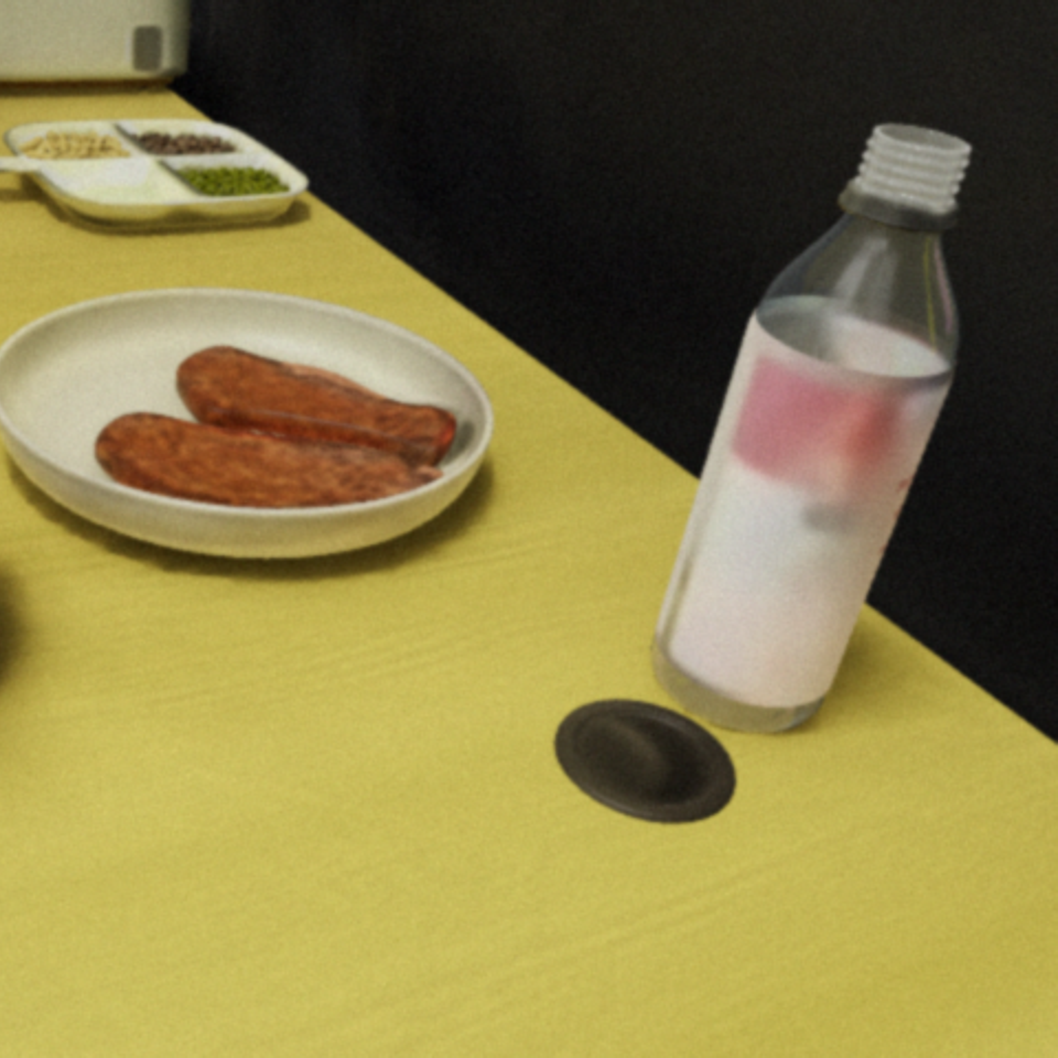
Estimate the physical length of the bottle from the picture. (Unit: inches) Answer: 7.6
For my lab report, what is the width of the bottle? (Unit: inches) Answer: 2.3
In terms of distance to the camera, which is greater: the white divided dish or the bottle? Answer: white divided dish
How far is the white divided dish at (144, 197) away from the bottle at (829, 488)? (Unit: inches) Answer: 21.6
